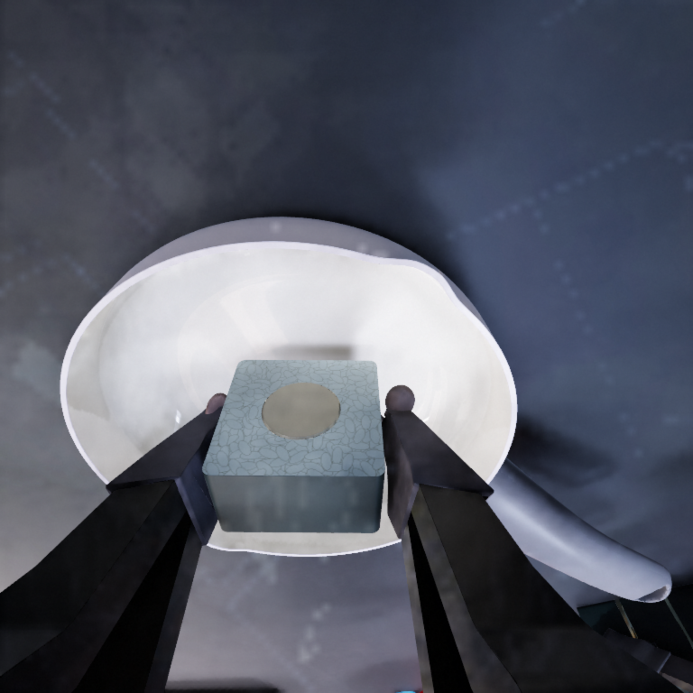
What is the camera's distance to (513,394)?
0.101 meters

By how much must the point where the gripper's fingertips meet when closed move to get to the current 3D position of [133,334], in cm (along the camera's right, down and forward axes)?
(-4.9, -2.1, 0.7)

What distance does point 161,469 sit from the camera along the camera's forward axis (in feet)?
0.266

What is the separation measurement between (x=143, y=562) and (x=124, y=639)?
20mm

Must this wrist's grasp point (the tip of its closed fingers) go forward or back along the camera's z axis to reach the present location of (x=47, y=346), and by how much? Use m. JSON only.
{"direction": "forward", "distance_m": 0.021}

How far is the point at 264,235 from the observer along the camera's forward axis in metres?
0.080

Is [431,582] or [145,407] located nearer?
[431,582]

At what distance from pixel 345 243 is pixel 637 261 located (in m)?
0.086

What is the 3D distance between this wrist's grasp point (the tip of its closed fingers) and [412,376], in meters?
0.041

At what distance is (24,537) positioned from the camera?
19.6cm

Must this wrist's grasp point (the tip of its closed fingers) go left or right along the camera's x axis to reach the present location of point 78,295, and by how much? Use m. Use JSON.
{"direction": "left", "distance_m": 0.066}

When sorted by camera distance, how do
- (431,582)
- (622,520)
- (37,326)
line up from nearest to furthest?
(431,582) < (37,326) < (622,520)

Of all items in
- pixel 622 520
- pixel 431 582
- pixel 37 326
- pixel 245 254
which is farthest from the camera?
pixel 622 520

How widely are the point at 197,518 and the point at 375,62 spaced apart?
10.3 cm

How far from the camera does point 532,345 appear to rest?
0.130 m

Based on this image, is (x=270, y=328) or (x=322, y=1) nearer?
(x=322, y=1)

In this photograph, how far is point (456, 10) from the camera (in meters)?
0.082

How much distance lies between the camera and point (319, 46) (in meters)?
0.085

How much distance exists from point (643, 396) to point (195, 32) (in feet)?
0.546

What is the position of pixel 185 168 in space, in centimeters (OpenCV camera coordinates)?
(-3.8, -4.2, 9.9)

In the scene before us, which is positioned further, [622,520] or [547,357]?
[622,520]

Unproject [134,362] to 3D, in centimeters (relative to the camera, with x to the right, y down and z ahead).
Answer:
(-6.2, 0.5, 12.3)

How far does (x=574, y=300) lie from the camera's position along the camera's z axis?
12.1 cm

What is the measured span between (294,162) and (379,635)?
0.286 m

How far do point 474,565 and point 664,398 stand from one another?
0.124 metres

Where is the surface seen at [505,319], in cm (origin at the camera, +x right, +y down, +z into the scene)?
(4.8, -0.8, 12.5)

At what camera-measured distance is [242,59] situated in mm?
86
